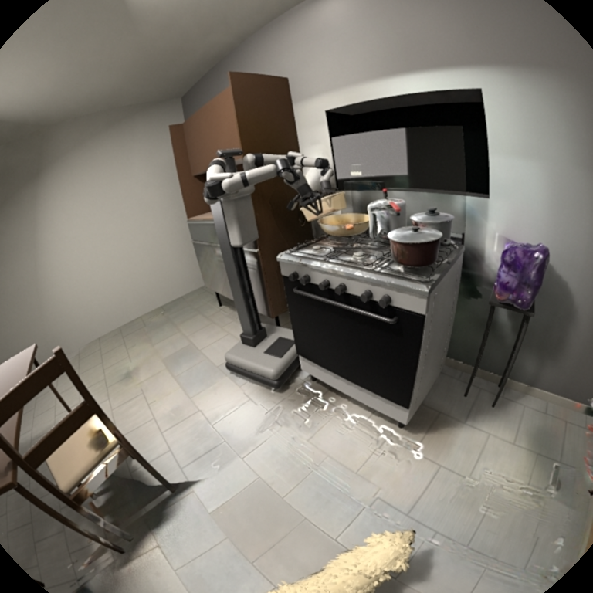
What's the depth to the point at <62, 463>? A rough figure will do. 66 cm
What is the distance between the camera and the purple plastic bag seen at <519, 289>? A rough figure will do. 85 cm
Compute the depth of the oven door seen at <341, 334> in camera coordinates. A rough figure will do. 123 cm
